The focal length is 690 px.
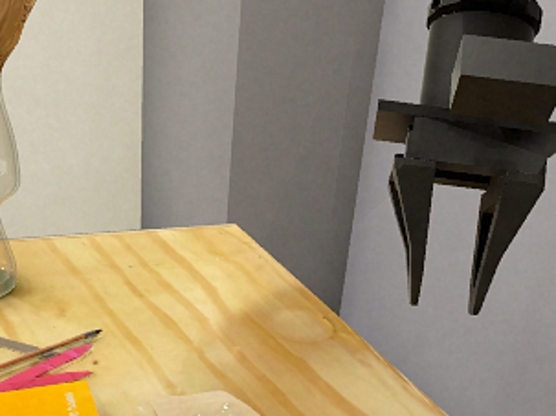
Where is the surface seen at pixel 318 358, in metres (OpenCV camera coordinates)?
(0.034, 0.125, 0.557)

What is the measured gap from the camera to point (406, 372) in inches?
83.76

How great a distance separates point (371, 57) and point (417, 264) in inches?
76.22

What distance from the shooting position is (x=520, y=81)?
0.276 m

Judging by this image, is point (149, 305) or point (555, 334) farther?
point (555, 334)

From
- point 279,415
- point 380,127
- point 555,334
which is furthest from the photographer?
point 555,334

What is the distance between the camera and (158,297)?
63.6 centimetres

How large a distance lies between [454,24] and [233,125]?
1742 millimetres

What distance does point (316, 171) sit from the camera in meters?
2.263

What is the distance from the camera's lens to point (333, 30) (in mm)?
2125

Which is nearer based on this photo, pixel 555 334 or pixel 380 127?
pixel 380 127

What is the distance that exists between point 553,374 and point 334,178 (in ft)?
3.249

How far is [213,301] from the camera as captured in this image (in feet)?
2.096

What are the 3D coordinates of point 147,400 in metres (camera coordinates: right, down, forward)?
(-0.092, 0.137, 0.482)

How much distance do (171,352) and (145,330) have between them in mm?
42

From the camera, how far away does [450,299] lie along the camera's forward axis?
192.0cm

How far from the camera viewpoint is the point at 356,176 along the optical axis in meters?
2.339

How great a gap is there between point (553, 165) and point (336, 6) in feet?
2.828

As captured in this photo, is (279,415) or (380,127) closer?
(380,127)

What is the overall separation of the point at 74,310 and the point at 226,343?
0.456 ft

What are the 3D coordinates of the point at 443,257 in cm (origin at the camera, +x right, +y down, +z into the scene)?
(47.6, 14.4, 194.3)

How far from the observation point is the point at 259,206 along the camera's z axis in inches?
87.20

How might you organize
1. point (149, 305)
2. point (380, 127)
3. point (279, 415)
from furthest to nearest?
point (149, 305)
point (279, 415)
point (380, 127)
